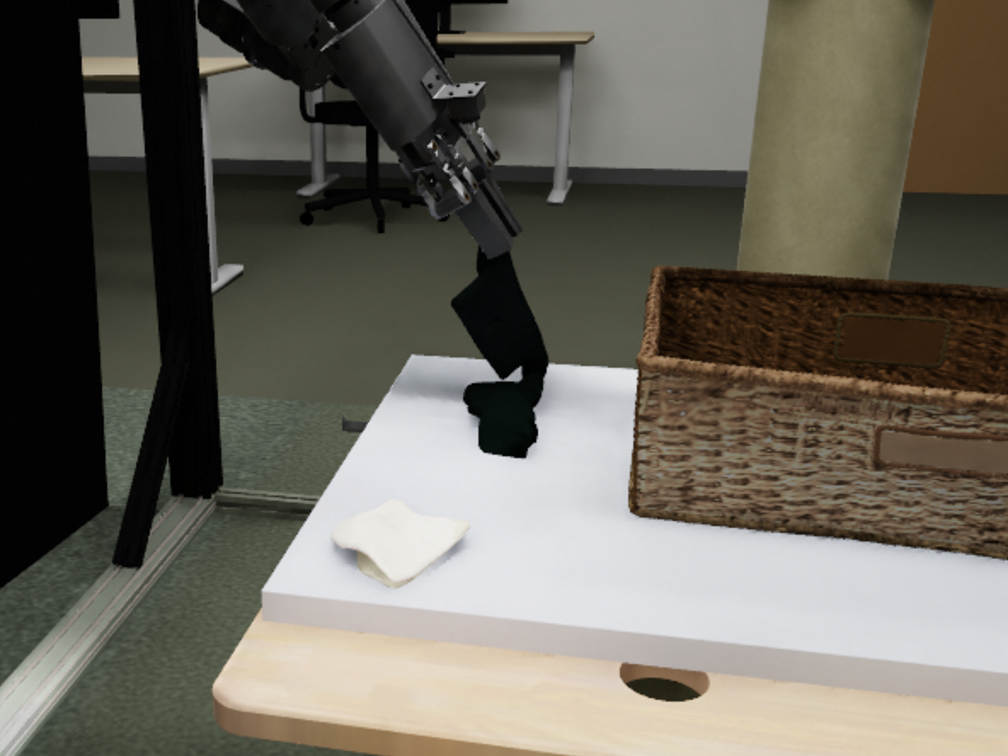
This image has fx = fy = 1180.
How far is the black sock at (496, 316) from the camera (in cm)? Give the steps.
Physical size ~ 5.8 cm
Endpoints: (466, 328), (529, 304)
Size in pixels = sqrt((529 - 466)**2 + (328 - 304)**2) = 67 px
Depth = focal length * physical size / size in pixels = 1180 * 5.8 / 67 = 102.1 cm
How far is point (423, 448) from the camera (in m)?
0.94
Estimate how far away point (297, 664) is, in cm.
68.4
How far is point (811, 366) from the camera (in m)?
0.99
